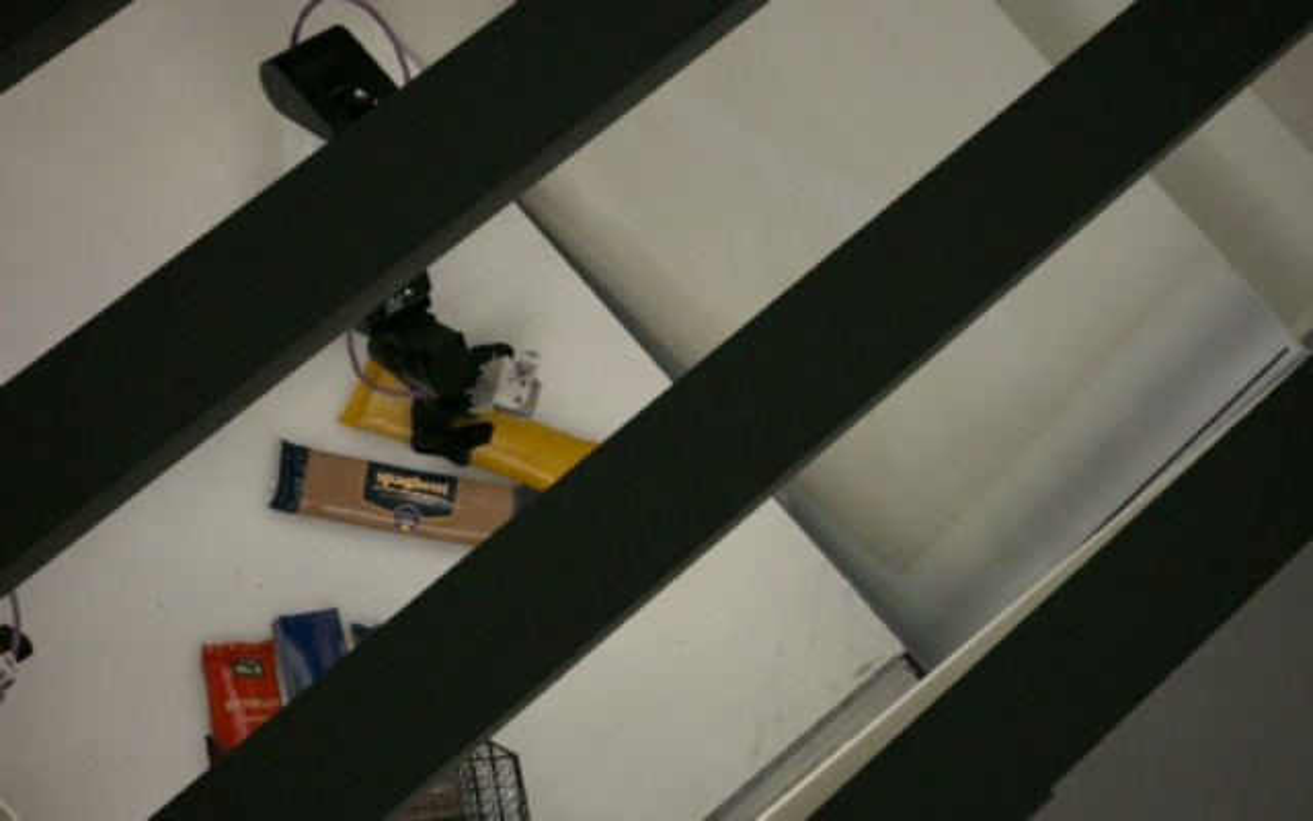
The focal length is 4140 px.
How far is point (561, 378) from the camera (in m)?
4.57
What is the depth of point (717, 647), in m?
4.49
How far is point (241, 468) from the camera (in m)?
4.41
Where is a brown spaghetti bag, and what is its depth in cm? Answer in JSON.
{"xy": [351, 499], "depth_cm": 440.6}
